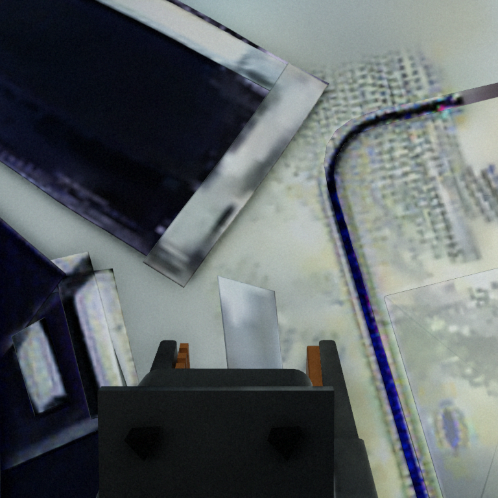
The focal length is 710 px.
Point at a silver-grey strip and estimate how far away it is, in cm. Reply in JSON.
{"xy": [261, 338], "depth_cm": 19.3}
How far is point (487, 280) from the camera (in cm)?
20.0
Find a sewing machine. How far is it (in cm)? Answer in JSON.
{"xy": [410, 198], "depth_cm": 20.6}
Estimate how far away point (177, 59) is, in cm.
21.6
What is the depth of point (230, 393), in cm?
8.1
